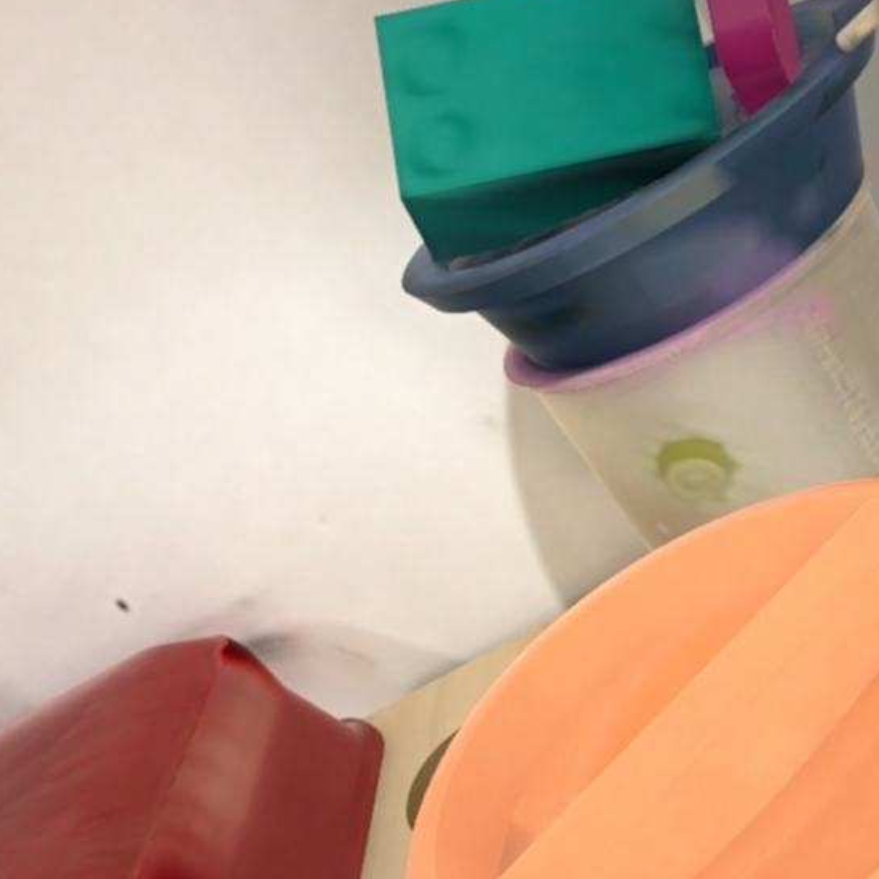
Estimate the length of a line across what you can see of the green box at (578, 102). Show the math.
Real size ~ 13.0 cm
Opposite edges: (391, 142), (709, 75)
Size in the image = sqrt((709 - 391)**2 + (142 - 75)**2) = 325 px
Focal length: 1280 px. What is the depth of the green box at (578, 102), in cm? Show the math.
Depth = focal length * real size / size in the image = 1280 * 13.0 / 325 = 51.2 cm
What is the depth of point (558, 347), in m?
0.559
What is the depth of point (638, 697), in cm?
30.1
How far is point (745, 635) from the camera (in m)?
0.262
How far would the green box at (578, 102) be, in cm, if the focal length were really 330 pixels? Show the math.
Depth = focal length * real size / size in the image = 330 * 13.0 / 325 = 13.2 cm
